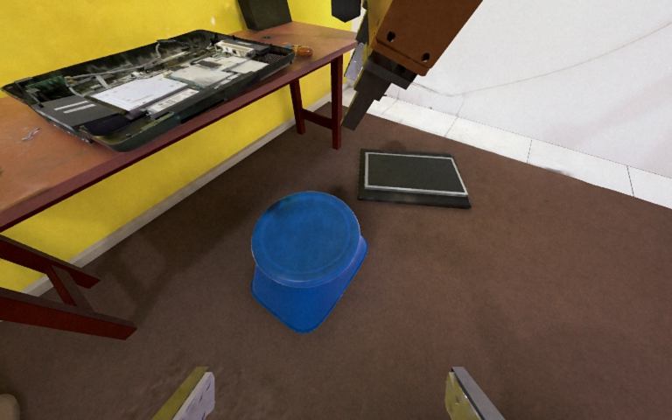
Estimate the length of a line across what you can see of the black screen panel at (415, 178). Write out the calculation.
Real span ≈ 46.3 cm
Endpoints: (358, 175), (462, 181)
Apparent span = √((462 - 358)² + (181 - 175)²) = 104 px
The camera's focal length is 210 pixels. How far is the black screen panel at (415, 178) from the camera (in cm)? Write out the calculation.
Depth = focal length · real span / apparent span = 210 · 46.3 / 104 = 93.5 cm
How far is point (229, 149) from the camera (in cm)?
103.9
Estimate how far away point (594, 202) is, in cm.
90.8
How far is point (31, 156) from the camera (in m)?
0.35
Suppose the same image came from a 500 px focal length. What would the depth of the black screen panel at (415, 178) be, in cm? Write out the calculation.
Depth = focal length · real span / apparent span = 500 · 46.3 / 104 = 222.6 cm
